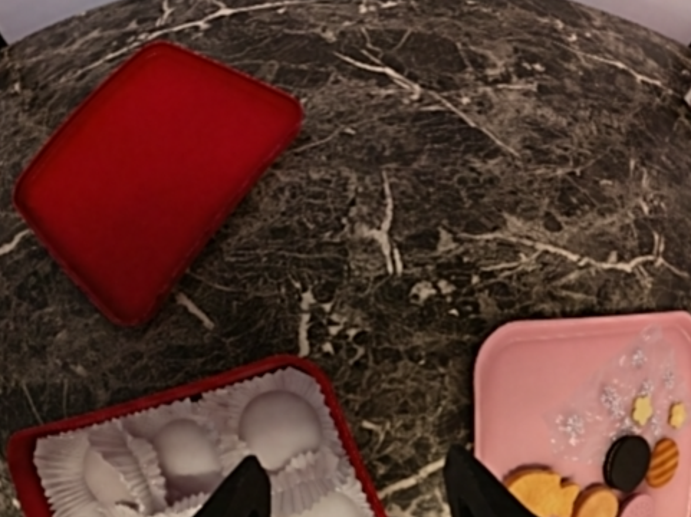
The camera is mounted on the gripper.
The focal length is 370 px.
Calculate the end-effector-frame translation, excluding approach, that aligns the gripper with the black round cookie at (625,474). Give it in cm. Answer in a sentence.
To point right at the black round cookie at (625,474), I need to shift 17.5 cm to the right and 10.8 cm down.
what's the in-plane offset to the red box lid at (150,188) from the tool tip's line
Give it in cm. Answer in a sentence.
The lateral and vertical move bringing the gripper in line with the red box lid at (150,188) is 13.6 cm to the left and 5.2 cm up.
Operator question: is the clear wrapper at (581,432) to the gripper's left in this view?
no
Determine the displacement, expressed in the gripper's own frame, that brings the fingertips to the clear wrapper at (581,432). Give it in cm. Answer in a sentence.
The gripper should go 14.1 cm to the right, 8.4 cm down and 6.3 cm forward.
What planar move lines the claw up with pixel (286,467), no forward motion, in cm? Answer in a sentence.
Aiming the tool tip at pixel (286,467) without moving forward requires 3.7 cm to the left and 7.6 cm down.
